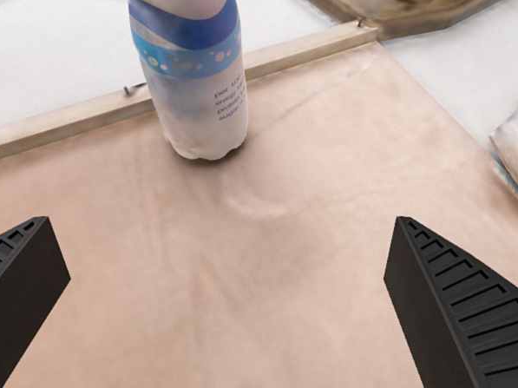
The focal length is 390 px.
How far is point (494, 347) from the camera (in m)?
0.083
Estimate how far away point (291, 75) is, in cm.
34.0
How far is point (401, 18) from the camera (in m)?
0.355
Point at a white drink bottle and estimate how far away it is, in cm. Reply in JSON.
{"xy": [191, 42], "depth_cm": 20.0}
